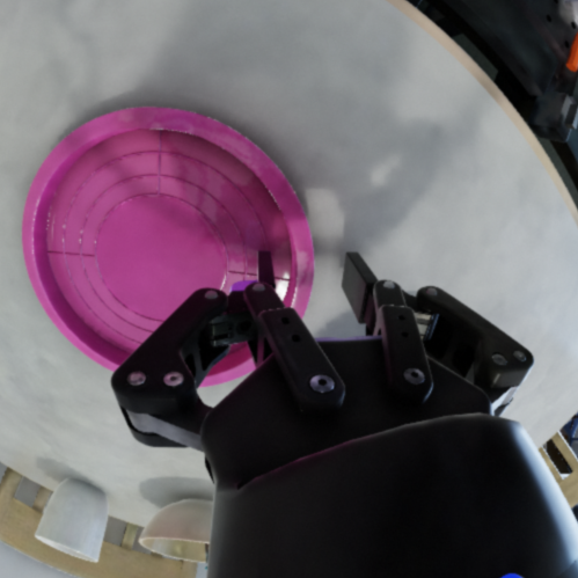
i need the depth for the point at [155, 229]
[cm] Leave out the unit. 16.1
Is the white mug seen at [70, 511] further back in the scene than the point at [425, 484]? Yes.
Verify: the point at [375, 117] has smaller depth from the camera than the point at [390, 302]. No.
Check which of the point at [445, 55] and the point at [317, 313] is farther from the camera. point at [317, 313]
depth from camera for the point at [411, 313]
[cm] Leave out the unit. 10.3
